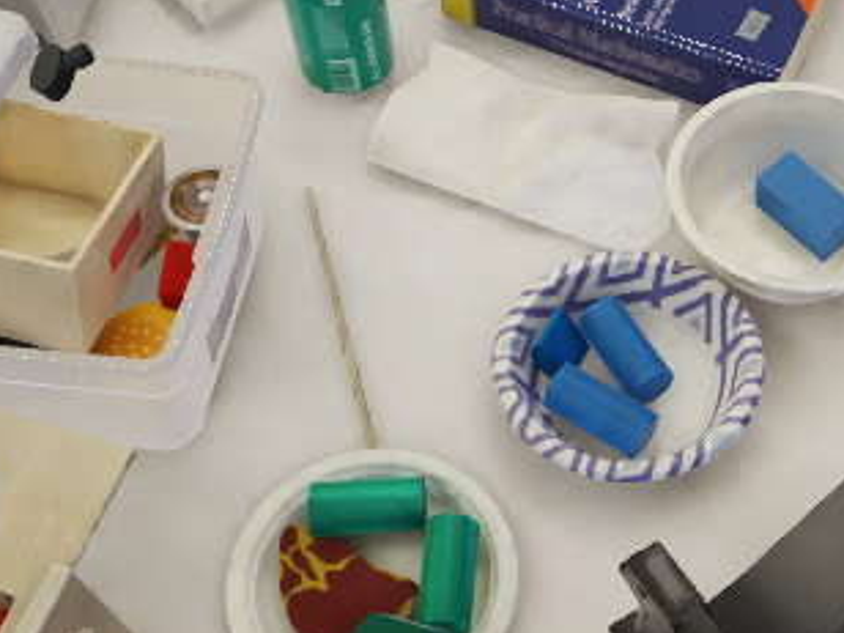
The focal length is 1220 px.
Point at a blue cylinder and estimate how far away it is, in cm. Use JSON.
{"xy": [631, 349], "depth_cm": 68.9}
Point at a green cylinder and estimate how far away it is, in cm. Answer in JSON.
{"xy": [448, 576], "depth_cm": 62.4}
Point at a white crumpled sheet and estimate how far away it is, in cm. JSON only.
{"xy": [480, 141], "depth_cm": 78.1}
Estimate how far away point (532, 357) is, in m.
0.70
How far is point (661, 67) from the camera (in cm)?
80.1
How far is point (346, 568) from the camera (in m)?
0.64
